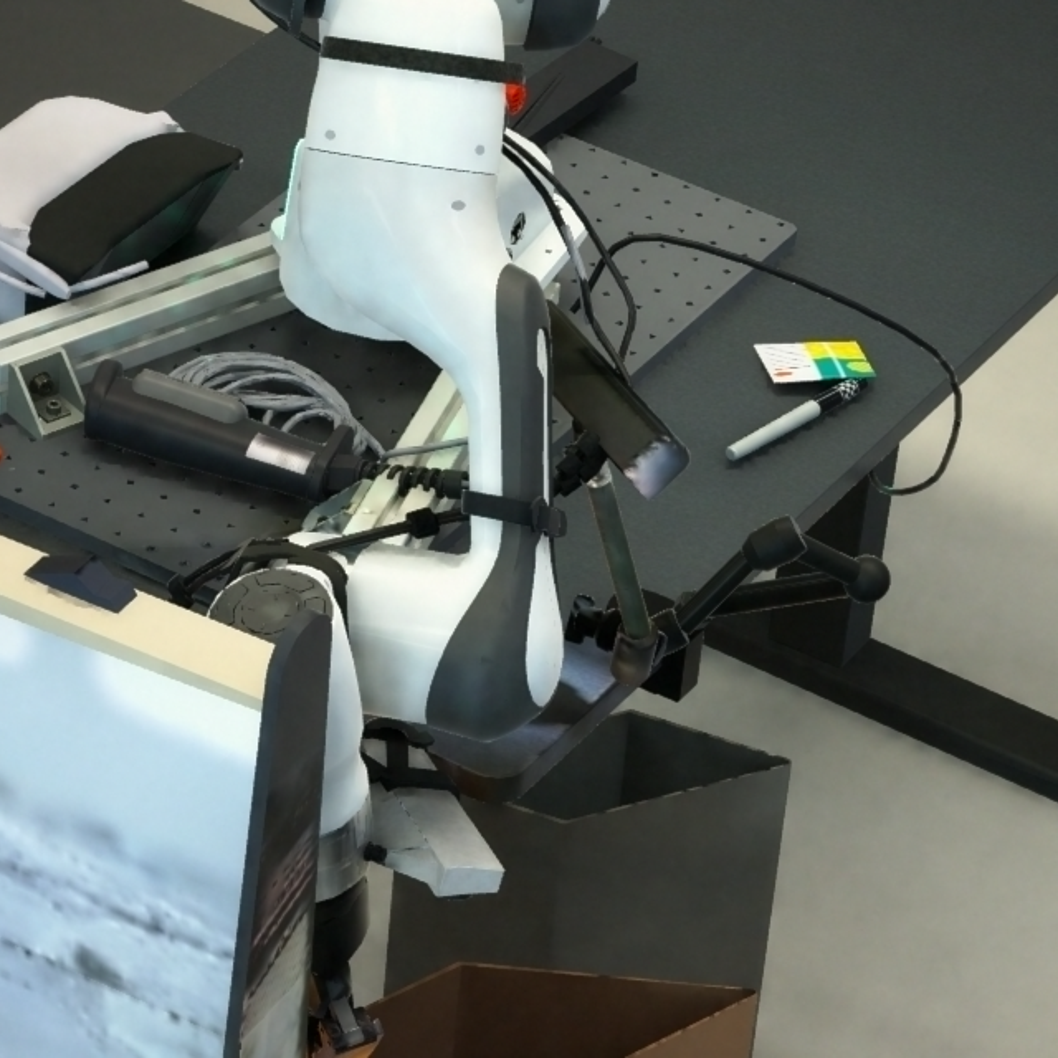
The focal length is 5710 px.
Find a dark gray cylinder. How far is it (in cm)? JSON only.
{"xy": [303, 471], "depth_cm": 360.3}
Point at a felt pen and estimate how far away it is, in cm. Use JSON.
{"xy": [815, 407], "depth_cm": 377.7}
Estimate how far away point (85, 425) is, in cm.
364.2
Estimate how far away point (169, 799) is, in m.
3.025
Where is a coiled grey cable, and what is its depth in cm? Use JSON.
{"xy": [190, 371], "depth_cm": 369.5}
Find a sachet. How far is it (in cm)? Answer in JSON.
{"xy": [779, 362], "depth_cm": 382.3}
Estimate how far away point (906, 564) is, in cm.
491.8
